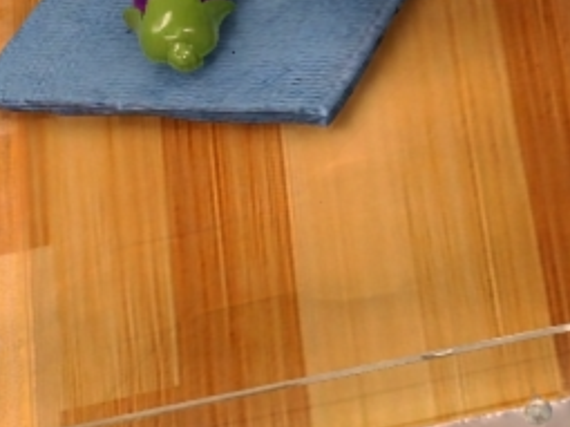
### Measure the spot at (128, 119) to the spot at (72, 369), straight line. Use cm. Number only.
10

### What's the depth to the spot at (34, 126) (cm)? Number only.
152

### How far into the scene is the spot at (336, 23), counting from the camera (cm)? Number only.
152

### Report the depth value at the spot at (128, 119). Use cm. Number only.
151

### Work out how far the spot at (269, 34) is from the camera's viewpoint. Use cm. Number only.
152

